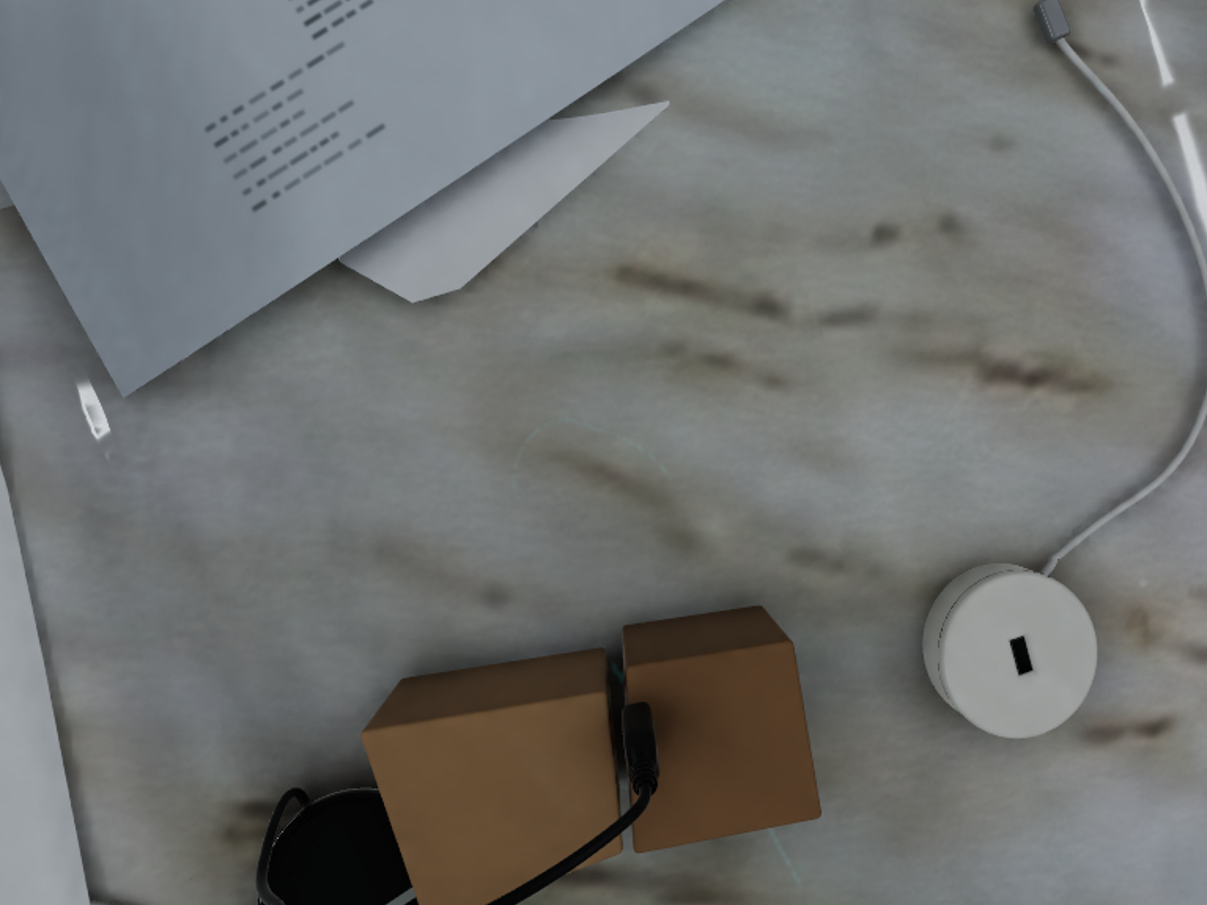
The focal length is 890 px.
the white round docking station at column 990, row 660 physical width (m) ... 0.06
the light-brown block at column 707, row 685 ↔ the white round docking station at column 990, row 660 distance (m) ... 0.11
